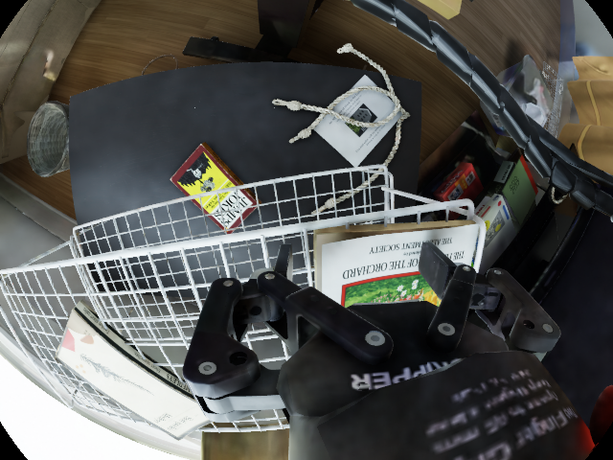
For this image, determine the depth of the white book seen at 94,350. Measure in cm. Round it.
Answer: Around 15 centimeters.
Depth difference? the beige rope seen at 289,104 vs. point 204,397. Measure in cm. Round it.
Answer: Around 40 centimeters.
i need the depth for the white wire shelf seen at 240,187
Measure in cm. Round it.
Answer: Around 33 centimeters.
